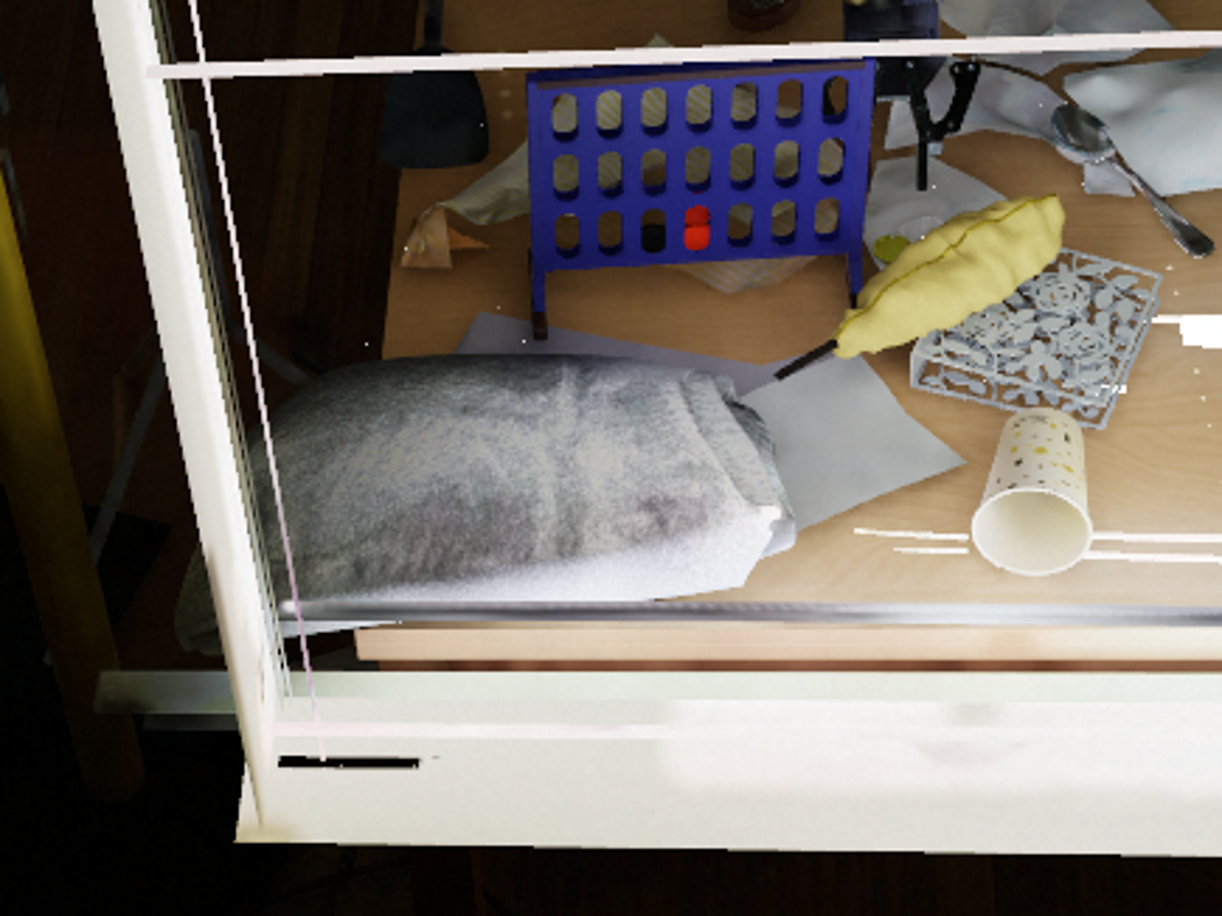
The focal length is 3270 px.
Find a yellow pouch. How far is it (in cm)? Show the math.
Pixel: (970, 259)
Endpoints: (829, 338), (1064, 212)
Apparent size = √((1064 - 829)² + (338 - 212)²) = 267 px
True size ≈ 21.2 cm
Distance = focal length · true size / apparent size = 3270 · 21.2 / 267 = 259.6 cm
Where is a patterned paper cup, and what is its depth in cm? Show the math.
Pixel: (1026, 538)
Endpoints: (1032, 408), (1032, 576)
Apparent size = 576 - 408 = 168 px
True size ≈ 12.9 cm
Distance = focal length · true size / apparent size = 3270 · 12.9 / 168 = 251.1 cm
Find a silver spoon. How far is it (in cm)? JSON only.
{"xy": [1096, 150], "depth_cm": 270.9}
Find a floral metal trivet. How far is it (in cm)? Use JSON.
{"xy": [1074, 372], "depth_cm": 251.1}
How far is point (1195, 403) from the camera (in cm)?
251.9
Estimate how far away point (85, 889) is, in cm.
323.5
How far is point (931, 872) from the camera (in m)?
3.162
